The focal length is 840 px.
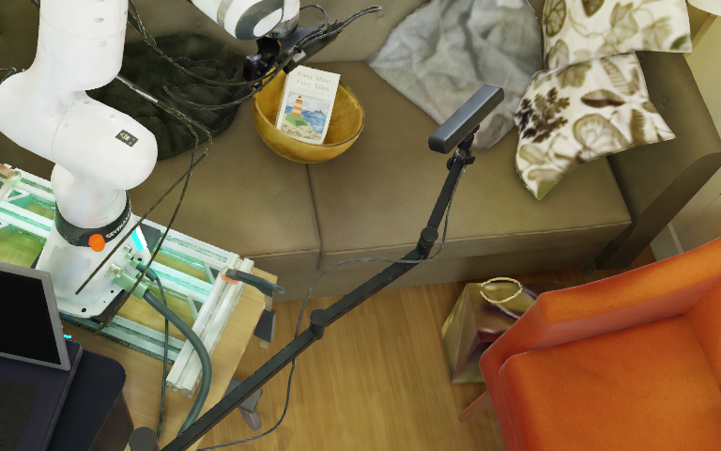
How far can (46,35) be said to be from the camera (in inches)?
43.40

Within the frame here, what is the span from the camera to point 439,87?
221.9 cm

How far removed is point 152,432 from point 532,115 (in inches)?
55.72

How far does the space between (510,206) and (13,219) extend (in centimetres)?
116.3

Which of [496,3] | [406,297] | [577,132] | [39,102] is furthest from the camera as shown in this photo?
[406,297]

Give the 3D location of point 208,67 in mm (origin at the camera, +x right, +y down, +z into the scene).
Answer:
(-385, -402, 2138)

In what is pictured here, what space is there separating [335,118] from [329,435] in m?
0.834

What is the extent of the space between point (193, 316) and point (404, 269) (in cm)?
42.1

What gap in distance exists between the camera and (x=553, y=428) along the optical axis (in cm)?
183.4

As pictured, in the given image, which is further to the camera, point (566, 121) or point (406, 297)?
point (406, 297)

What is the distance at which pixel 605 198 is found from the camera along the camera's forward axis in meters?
2.173

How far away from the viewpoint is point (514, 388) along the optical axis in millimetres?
1882

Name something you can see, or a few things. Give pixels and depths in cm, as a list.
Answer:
- floral pillow (586,123): 206.2 cm

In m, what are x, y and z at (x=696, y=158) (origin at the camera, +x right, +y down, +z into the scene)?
(0.784, -0.157, 1.967)

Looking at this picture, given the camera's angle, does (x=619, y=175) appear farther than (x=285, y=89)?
Yes

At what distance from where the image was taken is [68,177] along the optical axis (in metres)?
1.313

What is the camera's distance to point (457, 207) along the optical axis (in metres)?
2.095

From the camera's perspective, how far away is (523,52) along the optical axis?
225.0 cm
